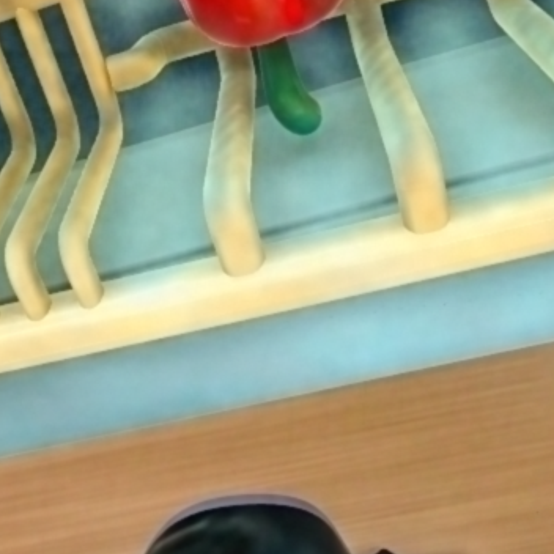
What depth would a depth sensor at the camera report for point (504, 227)?
The camera is 4.1 in from point (504, 227).

What depth would a depth sensor at the camera report for point (38, 443)?
The camera is 5.2 in from point (38, 443).

What depth would a depth sensor at the camera report for point (43, 247)?
The camera is 5.4 in from point (43, 247).

